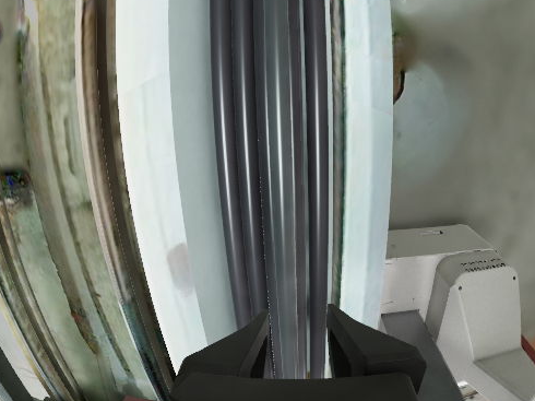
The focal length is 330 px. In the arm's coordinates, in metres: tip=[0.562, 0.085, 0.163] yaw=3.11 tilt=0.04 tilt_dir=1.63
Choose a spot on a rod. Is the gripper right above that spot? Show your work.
Rod: at (319, 113)
Where the gripper would land: (296, 252)
Gap right in the picture ≈ 0.015 m
Gap up in the picture ≈ 0.099 m
Picture right, in the arm's axes = (cos(yaw), sin(yaw)) = (cos(3.11), sin(3.11)) = (-1.000, 0.032)
Picture up, in the arm's axes = (-sin(yaw), cos(yaw)) = (-0.032, -1.000)
Move = gap right × picture right + gap up × picture up = 0.015 × (-1.000, 0.032) + 0.099 × (-0.032, -1.000) = (-0.018, -0.099) m
Target = tip + move = (0.562, 0.085) + (-0.018, -0.099) = (0.544, -0.014) m
Distance to move = √((-0.018)² + (-0.099)²) = 0.101 m
Lined up (within 0.02 m)? 0.101 ≥ 0.02, so no
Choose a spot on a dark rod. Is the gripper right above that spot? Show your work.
Dark rod: at (281, 197)
Where the gripper would land: (296, 252)
Gap right in the picture ≈ -0.009 m
Gap up in the picture ≈ 0.046 m
Picture right, in the arm's axes = (cos(yaw), sin(yaw)) = (cos(3.11), sin(3.11)) = (-1.000, 0.032)
Picture up, in the arm's axes = (-sin(yaw), cos(yaw)) = (-0.032, -1.000)
Move = gap right × picture right + gap up × picture up = -0.009 × (-1.000, 0.032) + 0.046 × (-0.032, -1.000) = (0.008, -0.046) m
Target = tip + move = (0.562, 0.085) + (0.008, -0.046) = (0.570, 0.039) m
Distance to move = √(0.008² + (-0.046)²) = 0.047 m
Lined up (within 0.02 m)? 0.047 ≥ 0.02, so no
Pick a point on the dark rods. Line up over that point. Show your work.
Dark rods: at (233, 198)
Where the gripper would land: (296, 252)
Gap right in the picture ≈ -0.043 m
Gap up in the picture ≈ 0.041 m
Picture right, in the arm's axes = (cos(yaw), sin(yaw)) = (cos(3.11), sin(3.11)) = (-1.000, 0.032)
Picture up, in the arm's axes = (-sin(yaw), cos(yaw)) = (-0.032, -1.000)
Move = gap right × picture right + gap up × picture up = -0.043 × (-1.000, 0.032) + 0.041 × (-0.032, -1.000) = (0.042, -0.042) m
Target = tip + move = (0.562, 0.085) + (0.042, -0.042) = (0.604, 0.043) m
Distance to move = √(0.042² + (-0.042)²) = 0.059 m
Already lined up (within 0.02 m)? 0.059 ≥ 0.02, so no
